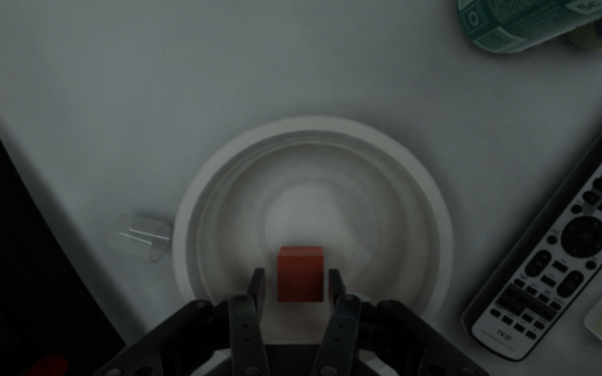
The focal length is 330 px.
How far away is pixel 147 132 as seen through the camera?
0.23 m

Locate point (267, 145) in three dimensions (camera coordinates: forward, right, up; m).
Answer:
(0.178, -0.018, 0.023)

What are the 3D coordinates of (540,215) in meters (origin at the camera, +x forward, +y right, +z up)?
(0.223, 0.165, -0.019)

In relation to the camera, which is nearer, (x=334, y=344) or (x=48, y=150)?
(x=334, y=344)

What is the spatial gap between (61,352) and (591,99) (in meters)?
1.47

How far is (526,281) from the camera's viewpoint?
0.22m

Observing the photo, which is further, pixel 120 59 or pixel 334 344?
pixel 120 59

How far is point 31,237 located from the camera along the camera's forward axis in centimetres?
104.0

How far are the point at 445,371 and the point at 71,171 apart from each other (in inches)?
10.14

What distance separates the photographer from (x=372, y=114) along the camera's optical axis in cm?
22.4

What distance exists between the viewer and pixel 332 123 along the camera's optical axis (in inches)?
6.58

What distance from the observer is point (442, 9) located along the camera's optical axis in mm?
212

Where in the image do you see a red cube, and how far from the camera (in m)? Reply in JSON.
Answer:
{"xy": [294, 262], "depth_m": 0.206}

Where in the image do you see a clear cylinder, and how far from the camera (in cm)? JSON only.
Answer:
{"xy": [145, 233], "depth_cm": 21.6}

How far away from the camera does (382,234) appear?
0.745 ft

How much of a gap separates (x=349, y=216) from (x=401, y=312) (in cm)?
9.1

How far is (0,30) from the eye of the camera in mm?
220

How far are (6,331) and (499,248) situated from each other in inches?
54.20

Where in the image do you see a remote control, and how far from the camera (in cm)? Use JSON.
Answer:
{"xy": [537, 294], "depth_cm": 22.1}
